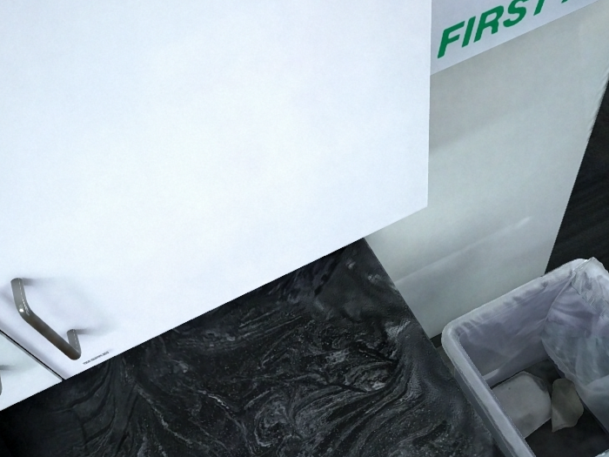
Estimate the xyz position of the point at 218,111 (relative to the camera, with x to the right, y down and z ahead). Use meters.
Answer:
(-0.068, -0.092, 0.491)

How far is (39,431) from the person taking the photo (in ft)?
3.708

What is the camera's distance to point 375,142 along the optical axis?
60.1cm

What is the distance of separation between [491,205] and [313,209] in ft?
3.080

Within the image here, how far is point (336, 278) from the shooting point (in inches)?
47.91

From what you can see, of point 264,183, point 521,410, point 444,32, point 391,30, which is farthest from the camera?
point 521,410

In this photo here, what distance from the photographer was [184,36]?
0.430 m

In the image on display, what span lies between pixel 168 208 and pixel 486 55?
0.735m

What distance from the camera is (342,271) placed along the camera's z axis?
122.4 cm

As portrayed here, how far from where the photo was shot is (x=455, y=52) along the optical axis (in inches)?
32.33

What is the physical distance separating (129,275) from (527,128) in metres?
0.978

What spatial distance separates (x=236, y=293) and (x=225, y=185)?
0.175 meters

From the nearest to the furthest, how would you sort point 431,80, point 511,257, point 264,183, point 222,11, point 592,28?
point 222,11 → point 264,183 → point 431,80 → point 592,28 → point 511,257

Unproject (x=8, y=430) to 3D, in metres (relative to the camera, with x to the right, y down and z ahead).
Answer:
(-0.545, 0.371, 1.141)

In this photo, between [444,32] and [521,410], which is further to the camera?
[521,410]

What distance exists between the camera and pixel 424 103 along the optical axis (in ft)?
1.931

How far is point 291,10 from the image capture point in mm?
451

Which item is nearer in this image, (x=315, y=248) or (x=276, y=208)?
(x=276, y=208)

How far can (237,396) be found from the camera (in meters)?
1.109

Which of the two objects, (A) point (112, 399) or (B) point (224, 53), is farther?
(A) point (112, 399)

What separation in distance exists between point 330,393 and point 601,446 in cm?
85.0

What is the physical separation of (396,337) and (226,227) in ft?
2.016

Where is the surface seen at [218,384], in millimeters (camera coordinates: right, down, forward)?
(-157, 285, 1128)
